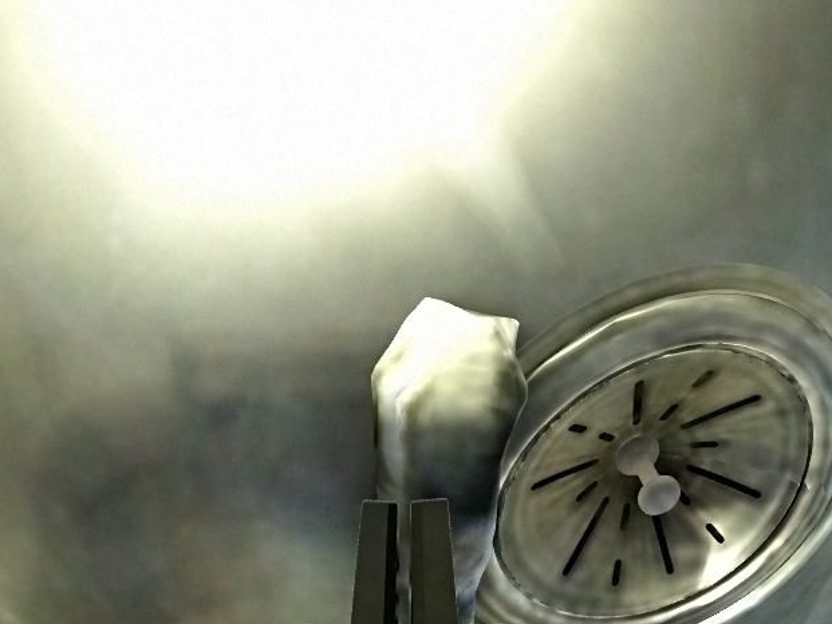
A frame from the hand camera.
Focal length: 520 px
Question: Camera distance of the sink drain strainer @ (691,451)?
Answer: Approx. 5.1 inches

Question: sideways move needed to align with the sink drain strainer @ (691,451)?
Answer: Right by 3.2 inches

